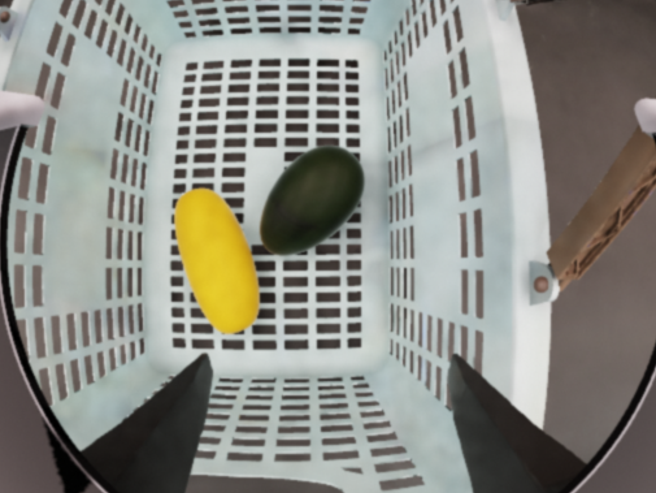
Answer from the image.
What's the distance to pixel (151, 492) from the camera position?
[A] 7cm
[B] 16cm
[A] 7cm
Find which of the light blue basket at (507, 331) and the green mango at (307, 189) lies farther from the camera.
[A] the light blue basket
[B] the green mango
[B] the green mango
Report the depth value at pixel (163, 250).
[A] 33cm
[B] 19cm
[A] 33cm
